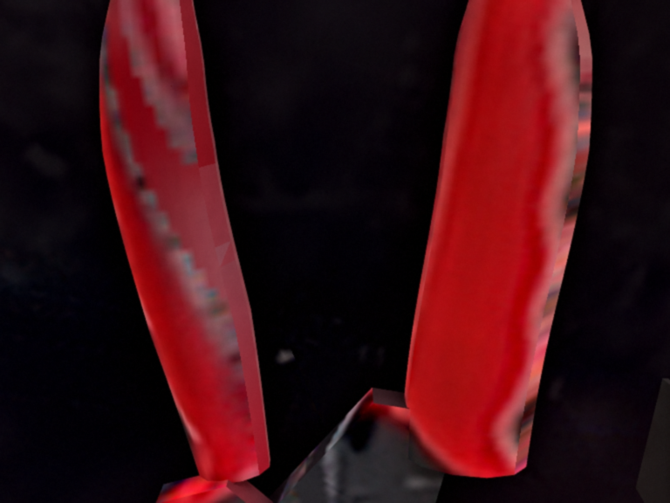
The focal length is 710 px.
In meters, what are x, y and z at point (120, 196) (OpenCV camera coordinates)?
(-0.030, -0.008, 0.099)

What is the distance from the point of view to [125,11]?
3.60 inches

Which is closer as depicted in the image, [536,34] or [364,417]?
[536,34]

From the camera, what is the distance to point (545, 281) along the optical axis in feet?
0.33

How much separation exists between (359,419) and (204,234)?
0.124ft

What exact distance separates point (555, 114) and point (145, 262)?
0.06m

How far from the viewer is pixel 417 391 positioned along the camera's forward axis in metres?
0.11

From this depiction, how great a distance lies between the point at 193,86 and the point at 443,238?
4.0 cm

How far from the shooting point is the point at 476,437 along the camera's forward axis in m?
0.11

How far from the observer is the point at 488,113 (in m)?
0.10

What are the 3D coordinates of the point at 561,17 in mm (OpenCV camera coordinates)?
(29, -30, 91)

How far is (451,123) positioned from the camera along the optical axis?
0.10 metres

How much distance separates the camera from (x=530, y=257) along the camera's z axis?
9.9cm

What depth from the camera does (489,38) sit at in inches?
3.64

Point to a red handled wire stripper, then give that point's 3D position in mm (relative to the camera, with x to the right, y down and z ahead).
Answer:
(509, 151), at (23, -13, 95)
